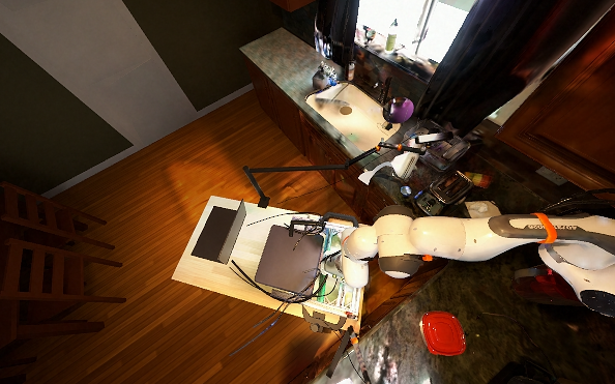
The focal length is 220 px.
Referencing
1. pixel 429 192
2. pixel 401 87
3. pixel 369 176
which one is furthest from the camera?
pixel 401 87

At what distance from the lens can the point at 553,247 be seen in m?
0.56

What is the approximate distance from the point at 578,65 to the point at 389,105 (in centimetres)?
85.6

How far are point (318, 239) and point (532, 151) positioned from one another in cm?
102.7

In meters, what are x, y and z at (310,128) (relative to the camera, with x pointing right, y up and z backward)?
(0.016, 0.558, -1.939)

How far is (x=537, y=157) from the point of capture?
83.8 cm

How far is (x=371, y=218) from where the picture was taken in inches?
75.55

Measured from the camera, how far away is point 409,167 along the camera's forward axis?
132.1 cm

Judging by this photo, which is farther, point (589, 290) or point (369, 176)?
point (369, 176)

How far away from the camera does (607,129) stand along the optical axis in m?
0.66

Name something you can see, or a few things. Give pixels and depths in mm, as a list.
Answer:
- pitcher [520, 283]: 1056 mm
- shiny purple disc [397, 113]: 1450 mm
- soap bottle [391, 37]: 1512 mm

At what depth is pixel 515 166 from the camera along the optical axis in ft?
4.34

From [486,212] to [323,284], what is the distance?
100.4cm

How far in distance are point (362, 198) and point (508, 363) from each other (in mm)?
1154

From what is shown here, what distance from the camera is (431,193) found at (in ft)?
3.90

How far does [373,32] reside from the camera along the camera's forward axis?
1.63 m

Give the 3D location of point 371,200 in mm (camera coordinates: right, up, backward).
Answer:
(486, -62, -1730)
